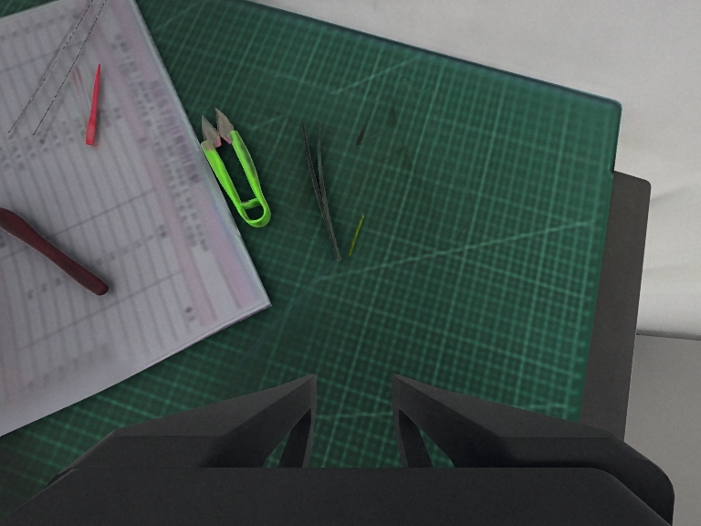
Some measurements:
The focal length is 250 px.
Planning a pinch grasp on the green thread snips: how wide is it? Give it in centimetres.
2.6
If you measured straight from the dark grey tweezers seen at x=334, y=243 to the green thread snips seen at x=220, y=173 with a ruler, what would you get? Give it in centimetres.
9.1
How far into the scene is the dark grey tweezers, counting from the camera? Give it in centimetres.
16.3
